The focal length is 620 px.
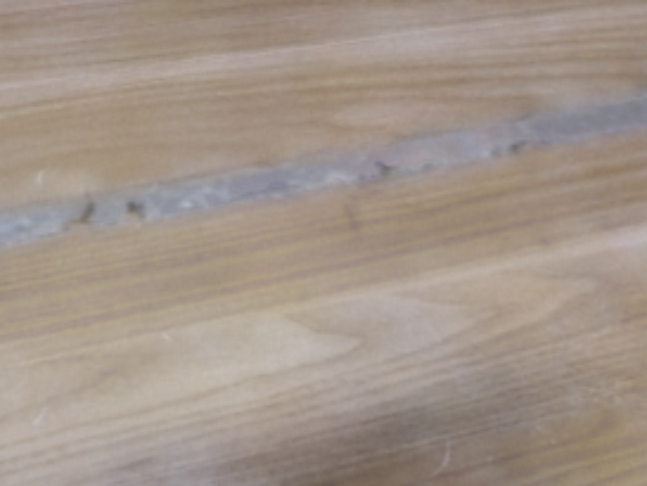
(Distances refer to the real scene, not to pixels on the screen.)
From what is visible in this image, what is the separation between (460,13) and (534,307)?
21.6cm

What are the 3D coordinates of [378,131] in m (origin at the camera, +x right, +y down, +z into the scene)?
(0.028, -0.061, 0.374)

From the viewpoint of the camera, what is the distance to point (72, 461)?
0.809ft

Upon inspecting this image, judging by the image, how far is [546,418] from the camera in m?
0.291

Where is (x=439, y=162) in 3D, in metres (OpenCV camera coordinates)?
(0.062, -0.042, 0.368)

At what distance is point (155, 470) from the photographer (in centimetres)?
25.0

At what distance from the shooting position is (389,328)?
0.305m

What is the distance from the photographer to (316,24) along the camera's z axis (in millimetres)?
417

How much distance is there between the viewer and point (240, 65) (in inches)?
15.31

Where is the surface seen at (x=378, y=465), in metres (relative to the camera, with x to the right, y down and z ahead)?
(0.023, 0.100, 0.266)

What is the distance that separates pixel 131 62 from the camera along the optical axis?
14.89 inches

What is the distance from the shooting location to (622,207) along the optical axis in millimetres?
367

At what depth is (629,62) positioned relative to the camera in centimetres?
43.4
